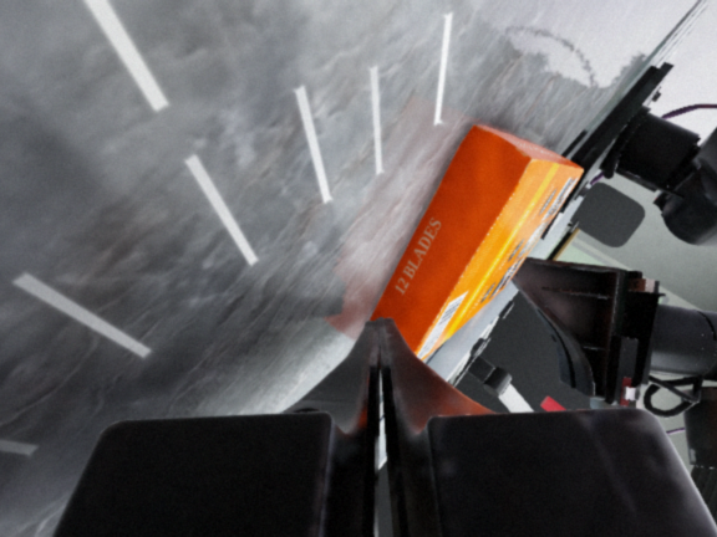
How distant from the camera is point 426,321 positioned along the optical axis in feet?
0.493

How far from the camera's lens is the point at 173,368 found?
0.086m

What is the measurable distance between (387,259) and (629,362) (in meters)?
0.239

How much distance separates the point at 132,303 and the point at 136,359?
0.047ft

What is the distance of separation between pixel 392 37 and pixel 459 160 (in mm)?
62

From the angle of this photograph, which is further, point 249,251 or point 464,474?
point 249,251

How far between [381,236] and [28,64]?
96 millimetres

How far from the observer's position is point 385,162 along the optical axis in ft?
0.335

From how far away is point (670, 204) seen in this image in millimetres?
373

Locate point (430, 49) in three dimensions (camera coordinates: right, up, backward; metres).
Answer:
(0.016, 0.049, -0.088)

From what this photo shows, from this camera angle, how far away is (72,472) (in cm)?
8.1

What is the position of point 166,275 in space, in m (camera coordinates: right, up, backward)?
(-0.032, -0.001, -0.069)

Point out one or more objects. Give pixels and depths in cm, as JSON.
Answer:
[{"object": "orange shaving razor pack", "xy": [512, 214], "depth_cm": 14.3}]

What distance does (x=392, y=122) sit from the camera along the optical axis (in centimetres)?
9.4

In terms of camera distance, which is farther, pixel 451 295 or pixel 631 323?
pixel 631 323

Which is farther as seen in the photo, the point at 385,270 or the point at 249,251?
the point at 385,270

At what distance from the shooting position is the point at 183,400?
96 mm

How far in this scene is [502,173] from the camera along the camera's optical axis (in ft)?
0.408
